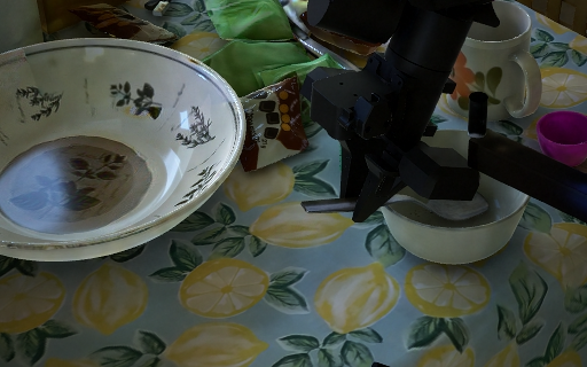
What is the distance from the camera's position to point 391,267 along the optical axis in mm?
1230

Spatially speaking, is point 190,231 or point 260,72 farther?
point 260,72

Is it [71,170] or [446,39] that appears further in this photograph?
[71,170]

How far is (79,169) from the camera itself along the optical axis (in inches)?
52.87

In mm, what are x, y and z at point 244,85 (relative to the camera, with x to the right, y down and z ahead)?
(-51, -103, 1427)

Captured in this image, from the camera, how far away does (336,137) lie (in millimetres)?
1094

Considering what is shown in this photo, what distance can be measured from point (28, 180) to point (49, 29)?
28.3cm

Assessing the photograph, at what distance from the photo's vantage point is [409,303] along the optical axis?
119.4 centimetres

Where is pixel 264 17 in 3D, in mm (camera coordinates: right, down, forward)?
(-33, -184, 1512)

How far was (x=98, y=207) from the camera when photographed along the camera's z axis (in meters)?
1.296

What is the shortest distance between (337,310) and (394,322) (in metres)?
0.052

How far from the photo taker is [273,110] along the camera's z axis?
1378mm

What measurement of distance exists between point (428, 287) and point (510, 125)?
25.9 centimetres

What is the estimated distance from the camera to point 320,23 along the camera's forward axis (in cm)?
107.4

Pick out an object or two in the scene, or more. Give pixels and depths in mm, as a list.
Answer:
- large white patterned bowl (69, 151): 1365 mm
- brown snack packet (282, 132): 1365 mm

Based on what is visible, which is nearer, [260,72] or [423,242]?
[423,242]

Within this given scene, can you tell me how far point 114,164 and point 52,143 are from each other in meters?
0.075

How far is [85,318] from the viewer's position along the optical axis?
1.193m
